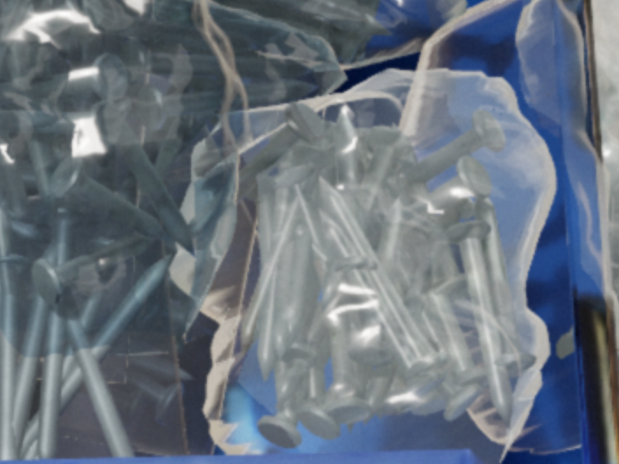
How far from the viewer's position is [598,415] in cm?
69.3

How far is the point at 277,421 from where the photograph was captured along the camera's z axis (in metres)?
0.699

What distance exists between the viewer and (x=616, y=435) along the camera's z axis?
0.693 metres

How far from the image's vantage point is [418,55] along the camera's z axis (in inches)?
30.32
